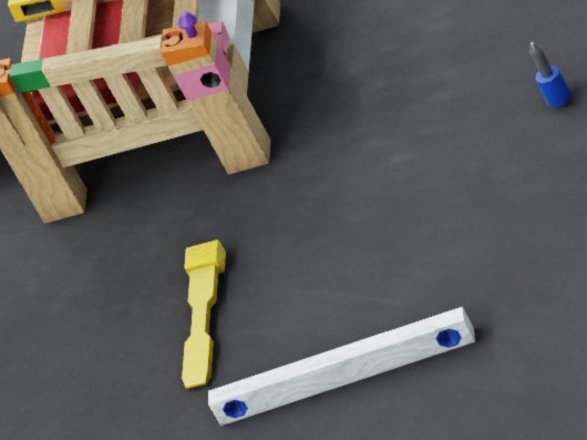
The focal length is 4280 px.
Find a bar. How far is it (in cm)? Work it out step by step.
Pixel: (383, 355)
Edges: (211, 409), (470, 323)
Span in pixels = √((470 − 211)² + (409 − 323)²) = 273 px
Actual span ≈ 17.4 cm
Distance from the camera = focal length × actual span ÷ span in pixels = 4280 × 17.4 ÷ 273 = 272.8 cm
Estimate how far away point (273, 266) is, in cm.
279.5
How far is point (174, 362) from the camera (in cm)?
276.4
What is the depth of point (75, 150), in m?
2.891
